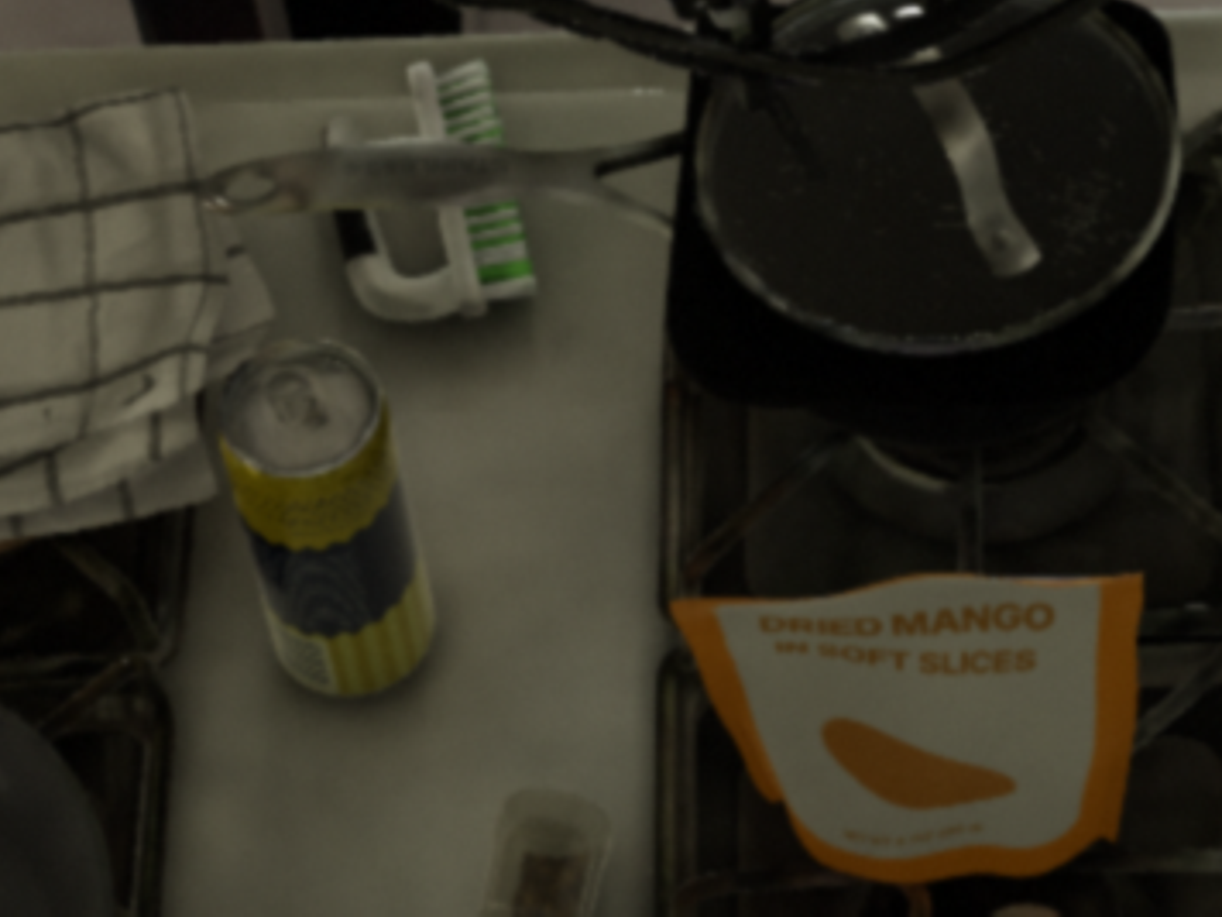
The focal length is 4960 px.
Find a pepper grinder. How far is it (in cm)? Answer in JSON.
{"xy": [550, 870], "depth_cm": 165.0}
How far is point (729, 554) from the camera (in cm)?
179.3
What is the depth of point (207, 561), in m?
1.76
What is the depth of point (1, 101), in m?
1.88
